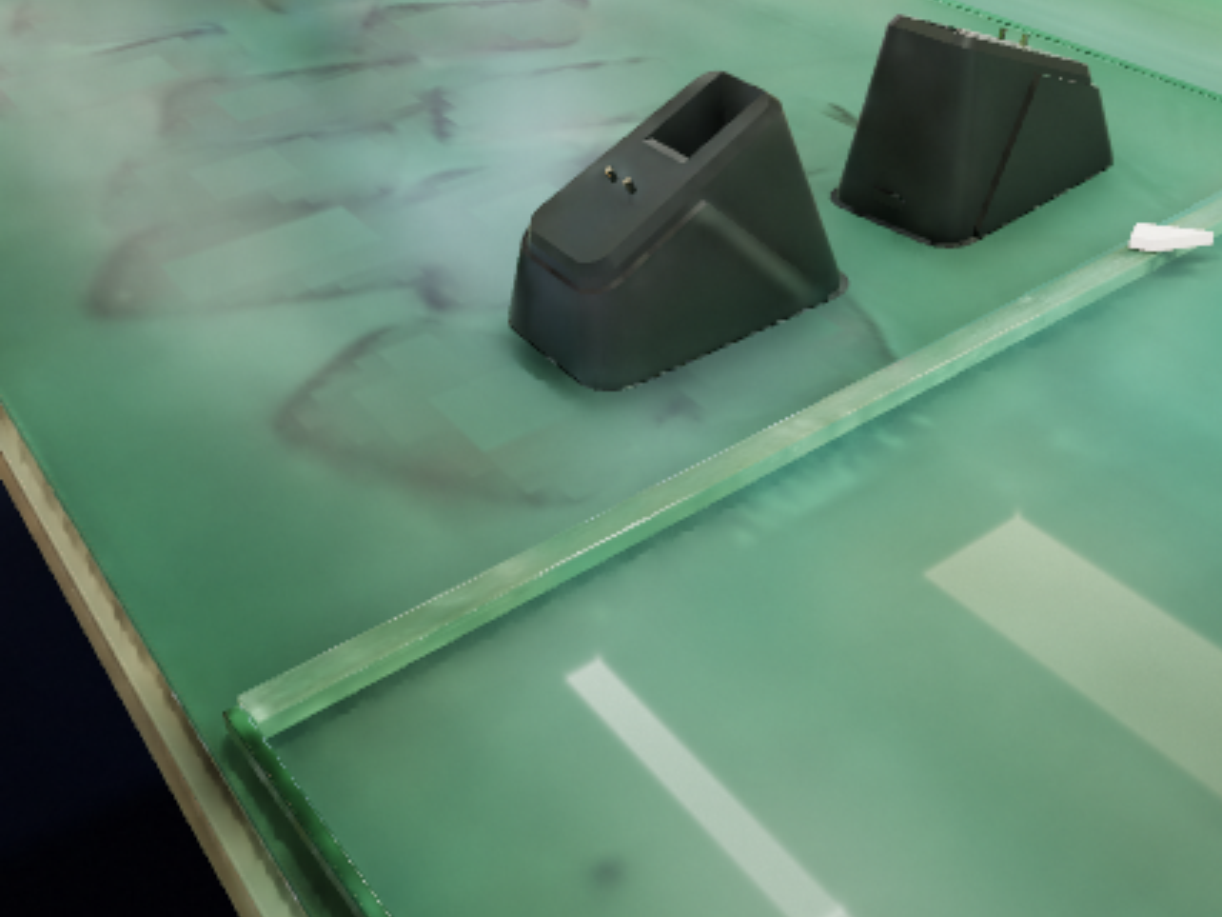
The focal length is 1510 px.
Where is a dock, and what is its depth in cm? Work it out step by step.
Location: (989, 107)
Edge pixels: (949, 248), (1016, 43)
Apparent span = √((1016 − 949)² + (248 − 43)²) = 216 px
Physical span ≈ 4.9 cm
Depth = focal length × physical span ÷ apparent span = 1510 × 4.9 ÷ 216 = 34.3 cm
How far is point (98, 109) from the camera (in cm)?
42.8
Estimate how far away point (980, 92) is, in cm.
33.5
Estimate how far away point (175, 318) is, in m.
0.33
